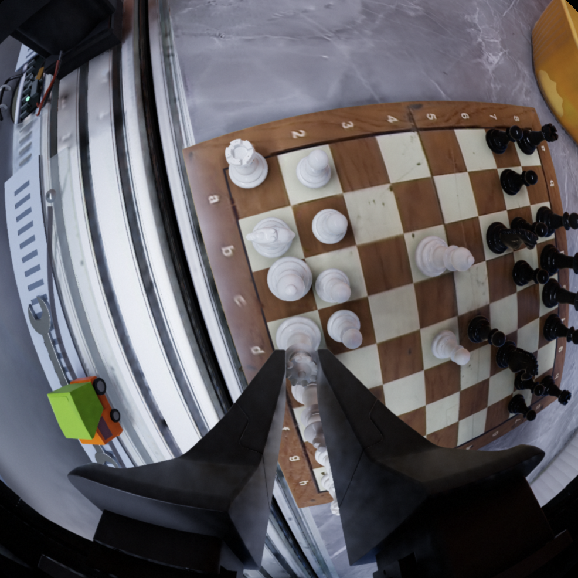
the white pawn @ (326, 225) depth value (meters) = 0.110
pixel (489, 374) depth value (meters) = 0.141
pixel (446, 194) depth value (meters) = 0.124
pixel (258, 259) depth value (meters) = 0.129
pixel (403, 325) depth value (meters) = 0.135
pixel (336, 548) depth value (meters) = 0.188
